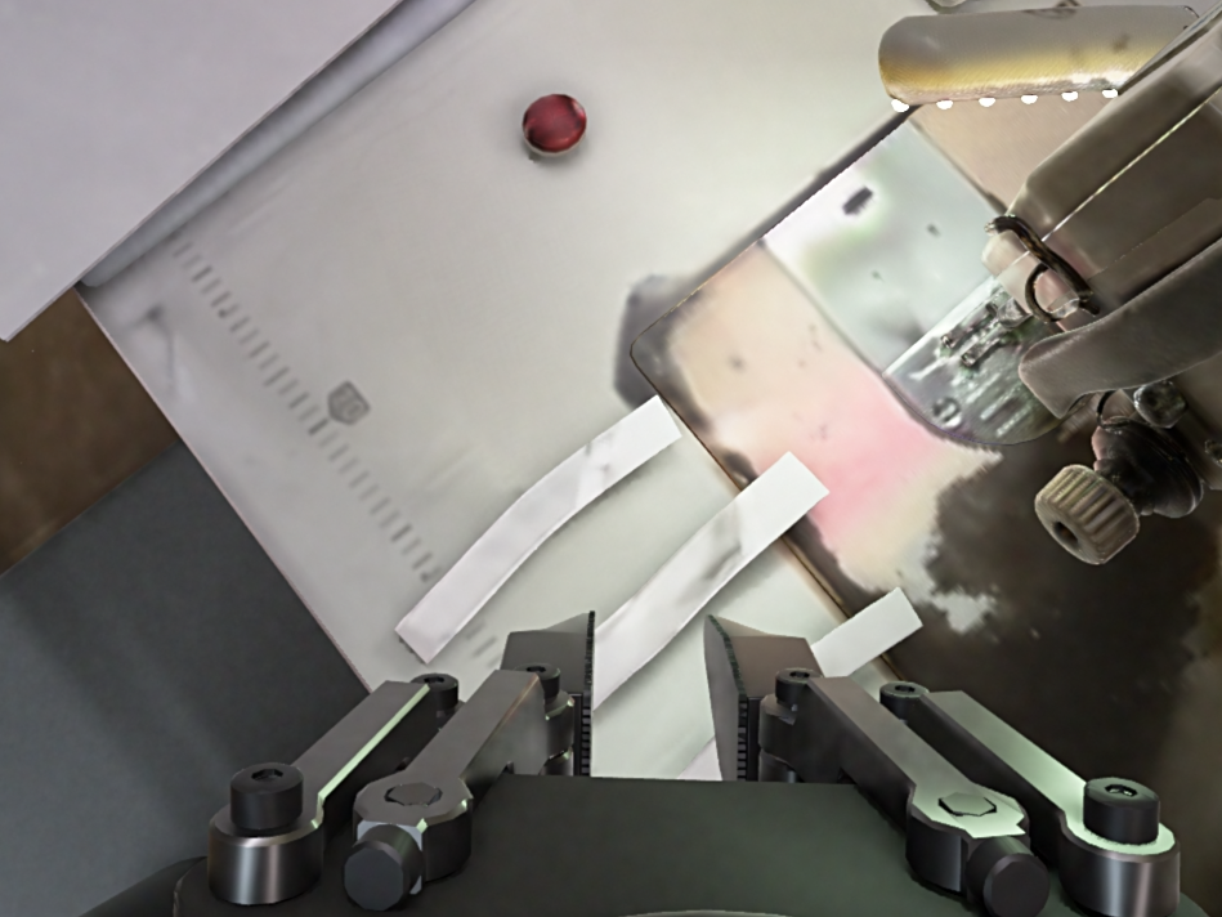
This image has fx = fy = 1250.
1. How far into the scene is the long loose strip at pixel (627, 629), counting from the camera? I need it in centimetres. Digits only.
35.0
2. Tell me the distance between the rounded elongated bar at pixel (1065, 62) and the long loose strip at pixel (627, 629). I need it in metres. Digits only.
0.189
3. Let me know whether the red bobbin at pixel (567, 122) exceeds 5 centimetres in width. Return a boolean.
false
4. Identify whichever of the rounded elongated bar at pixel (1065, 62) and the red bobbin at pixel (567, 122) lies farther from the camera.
red bobbin
